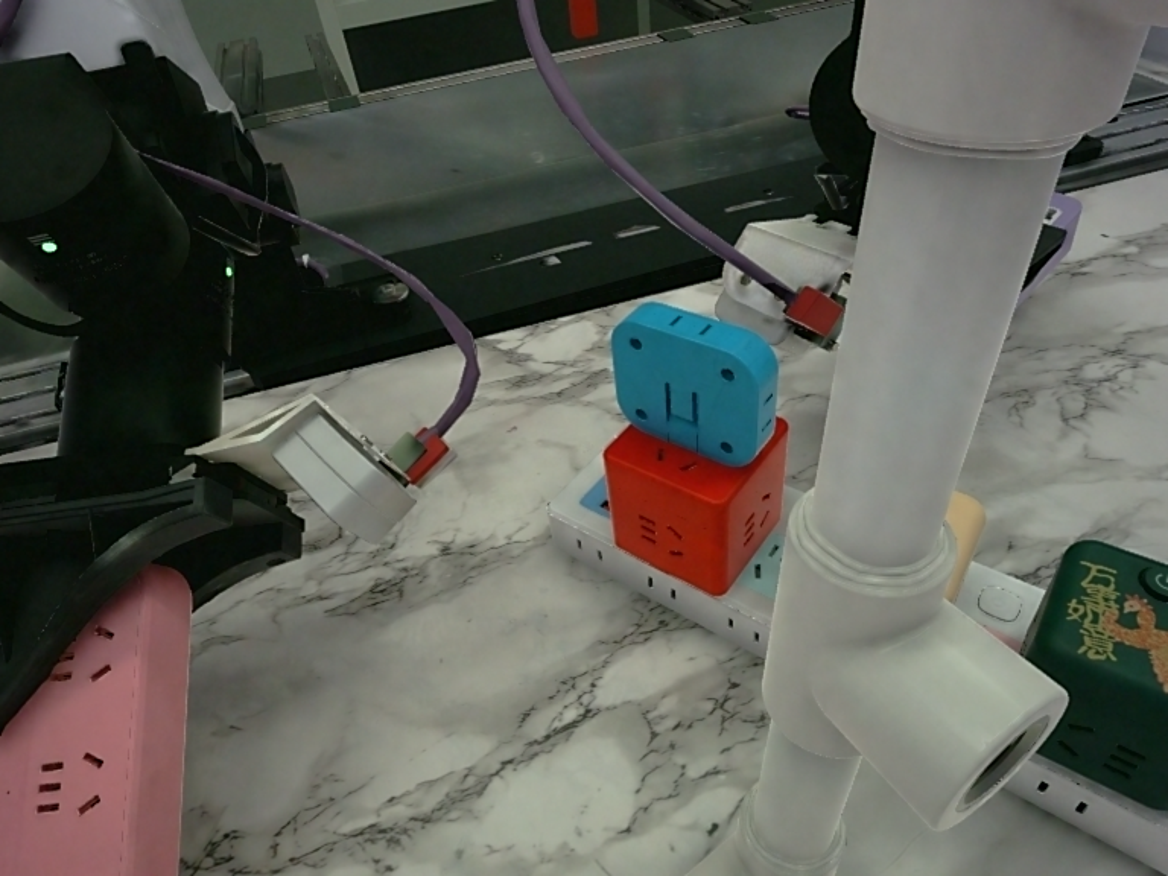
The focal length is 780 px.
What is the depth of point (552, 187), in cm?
72.7
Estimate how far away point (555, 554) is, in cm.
40.4
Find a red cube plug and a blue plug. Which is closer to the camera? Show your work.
Red cube plug: at (648, 504), depth ~ 32.6 cm
Blue plug: at (692, 373), depth ~ 29.2 cm
Comparison: 29.2 < 32.6
Closer: blue plug
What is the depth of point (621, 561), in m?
0.372
